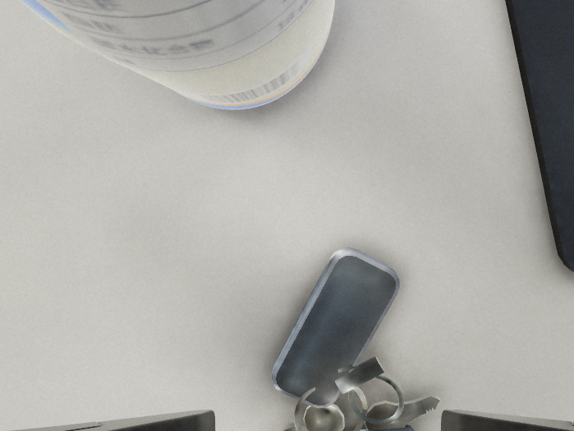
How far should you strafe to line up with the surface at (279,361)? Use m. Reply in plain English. Roughly 0.017 metres left.
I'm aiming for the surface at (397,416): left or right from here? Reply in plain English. It's right for the surface at (397,416).
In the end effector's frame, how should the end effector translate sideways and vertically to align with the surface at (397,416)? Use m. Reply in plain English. The gripper should go 0.031 metres right and 0.031 metres down.
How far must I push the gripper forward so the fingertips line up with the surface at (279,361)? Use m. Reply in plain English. Roughly 0.072 metres.
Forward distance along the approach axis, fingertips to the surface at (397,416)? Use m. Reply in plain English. About 0.074 metres, forward only.
